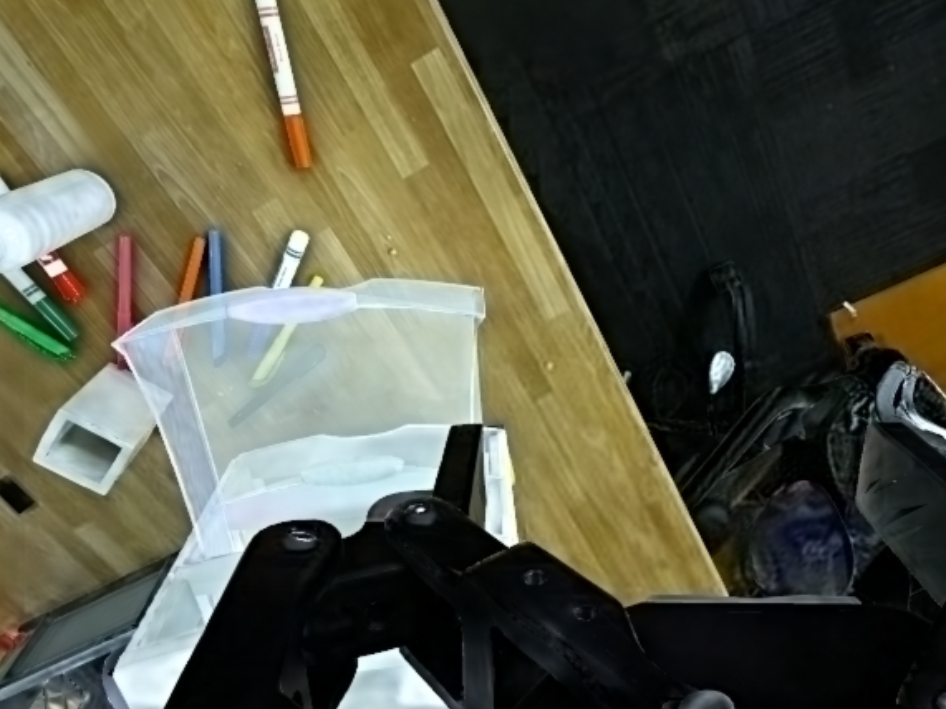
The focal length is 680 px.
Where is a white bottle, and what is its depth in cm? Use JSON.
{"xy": [19, 216], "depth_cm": 48.2}
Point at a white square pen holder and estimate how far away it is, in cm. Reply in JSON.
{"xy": [105, 448], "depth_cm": 66.8}
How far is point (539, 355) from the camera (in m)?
0.696
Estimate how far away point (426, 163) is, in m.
0.605
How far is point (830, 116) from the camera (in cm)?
133.2
